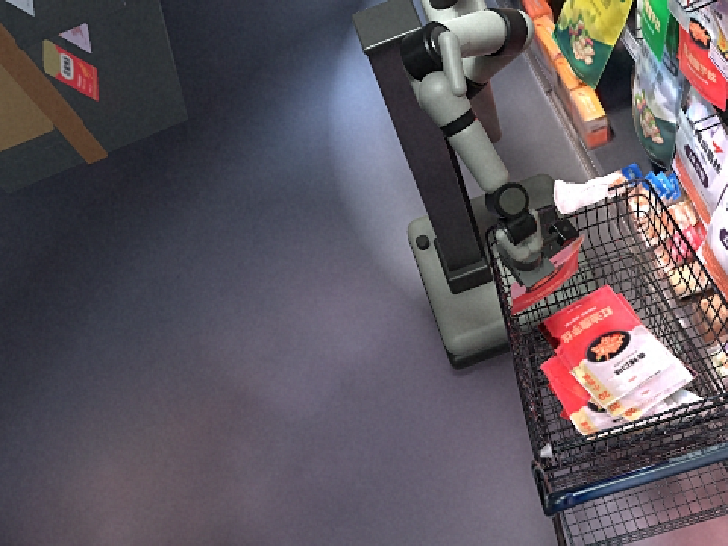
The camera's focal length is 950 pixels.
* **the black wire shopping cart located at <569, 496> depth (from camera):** 1.54m
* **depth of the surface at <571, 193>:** 1.96m
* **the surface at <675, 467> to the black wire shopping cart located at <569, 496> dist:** 0.18m
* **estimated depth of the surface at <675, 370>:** 1.82m
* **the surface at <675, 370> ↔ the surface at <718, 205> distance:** 0.59m
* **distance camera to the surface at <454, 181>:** 2.33m
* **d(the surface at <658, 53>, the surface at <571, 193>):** 0.48m
